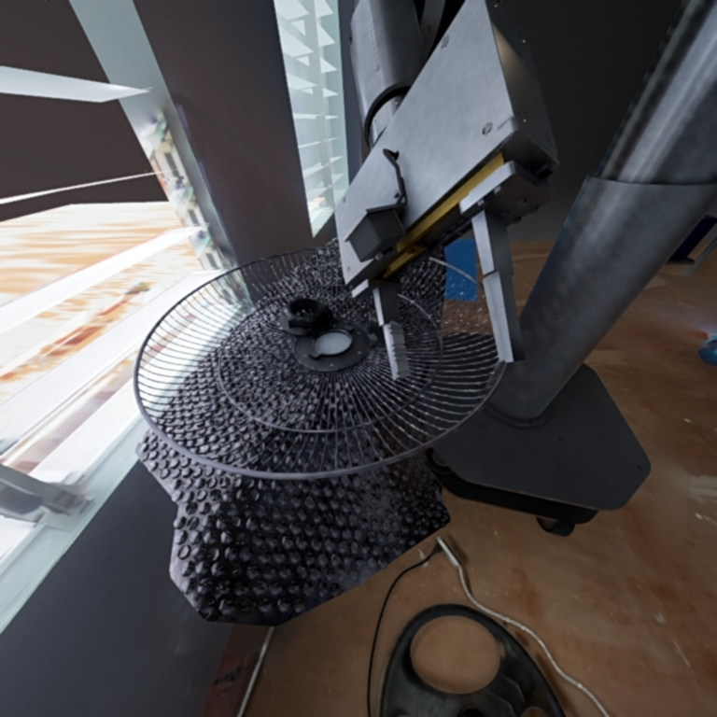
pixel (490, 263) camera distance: 12 cm.
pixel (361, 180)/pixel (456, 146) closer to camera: Pixel (456, 146).
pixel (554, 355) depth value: 52 cm.
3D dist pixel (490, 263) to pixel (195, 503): 30 cm.
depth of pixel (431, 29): 19 cm.
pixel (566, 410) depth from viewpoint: 71 cm.
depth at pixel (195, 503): 23 cm.
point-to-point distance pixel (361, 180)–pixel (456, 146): 9 cm.
